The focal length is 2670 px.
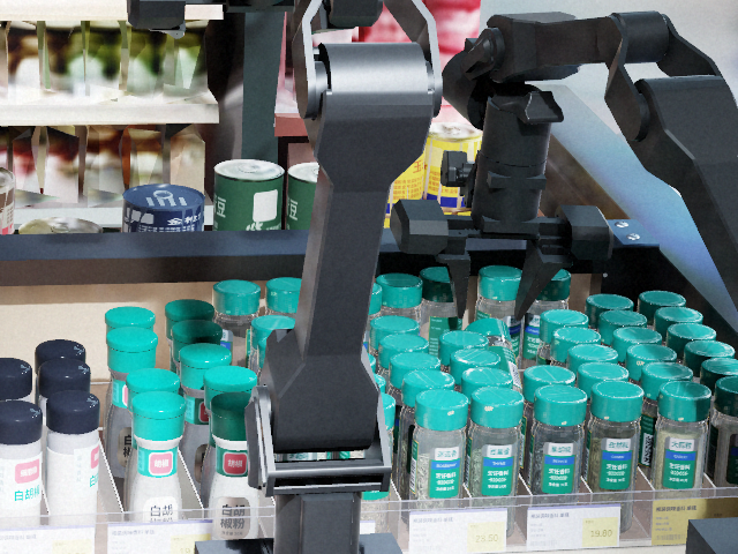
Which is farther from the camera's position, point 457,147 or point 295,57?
point 457,147

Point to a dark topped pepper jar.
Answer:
[80, 483]

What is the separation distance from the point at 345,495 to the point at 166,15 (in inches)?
15.51

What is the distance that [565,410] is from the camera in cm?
207.5

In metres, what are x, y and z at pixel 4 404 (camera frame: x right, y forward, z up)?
(-0.274, 2.006, -0.096)

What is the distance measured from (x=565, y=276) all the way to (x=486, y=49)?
26.4 cm

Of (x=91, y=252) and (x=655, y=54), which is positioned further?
(x=91, y=252)

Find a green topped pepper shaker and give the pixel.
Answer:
(168,425)

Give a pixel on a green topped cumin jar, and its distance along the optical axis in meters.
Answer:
[607, 471], 2.106 meters

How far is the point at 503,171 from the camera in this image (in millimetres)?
2247

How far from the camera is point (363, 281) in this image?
5.543 ft

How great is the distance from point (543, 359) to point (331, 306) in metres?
0.593

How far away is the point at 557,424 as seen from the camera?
6.819 ft

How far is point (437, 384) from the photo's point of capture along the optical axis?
6.890 feet

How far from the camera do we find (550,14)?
7.265 feet

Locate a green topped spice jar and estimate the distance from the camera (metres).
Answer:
[489,465], 2.080 metres

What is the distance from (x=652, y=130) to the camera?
1.975 m

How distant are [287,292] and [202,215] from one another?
1.351ft

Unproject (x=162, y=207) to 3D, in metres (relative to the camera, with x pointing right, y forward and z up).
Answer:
(-0.207, 2.678, 0.070)

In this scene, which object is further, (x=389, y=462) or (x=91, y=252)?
(x=91, y=252)

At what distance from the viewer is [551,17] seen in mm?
2193
